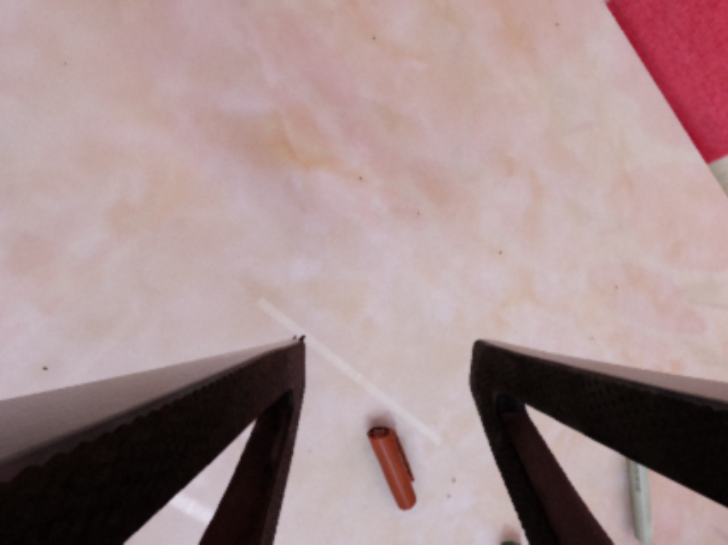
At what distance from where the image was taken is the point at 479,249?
178 millimetres

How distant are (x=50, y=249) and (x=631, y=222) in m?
0.346

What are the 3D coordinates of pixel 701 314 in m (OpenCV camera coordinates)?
(0.287, 0.036, 0.251)

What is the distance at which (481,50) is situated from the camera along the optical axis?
183 millimetres

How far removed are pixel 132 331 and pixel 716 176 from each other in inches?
19.75

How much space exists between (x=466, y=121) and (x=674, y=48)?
233 mm

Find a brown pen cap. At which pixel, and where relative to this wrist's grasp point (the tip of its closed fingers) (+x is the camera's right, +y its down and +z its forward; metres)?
(387, 440), offset (0.006, 0.060, 0.070)

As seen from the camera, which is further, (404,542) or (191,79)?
(404,542)

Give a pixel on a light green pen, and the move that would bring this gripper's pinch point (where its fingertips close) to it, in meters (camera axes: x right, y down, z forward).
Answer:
(636, 484), offset (0.185, 0.127, 0.134)

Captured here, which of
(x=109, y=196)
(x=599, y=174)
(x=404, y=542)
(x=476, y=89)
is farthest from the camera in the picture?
(x=599, y=174)

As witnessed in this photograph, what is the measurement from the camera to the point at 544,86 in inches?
7.84

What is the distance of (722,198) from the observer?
266 mm

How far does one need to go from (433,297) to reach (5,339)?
183mm

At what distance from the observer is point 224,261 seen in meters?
0.132

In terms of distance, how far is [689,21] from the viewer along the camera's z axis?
233 mm

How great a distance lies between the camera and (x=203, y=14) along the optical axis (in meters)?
0.132

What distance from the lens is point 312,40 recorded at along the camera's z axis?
0.148 m

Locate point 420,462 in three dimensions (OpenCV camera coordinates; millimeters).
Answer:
(31, 105, 161)

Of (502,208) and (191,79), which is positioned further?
(502,208)
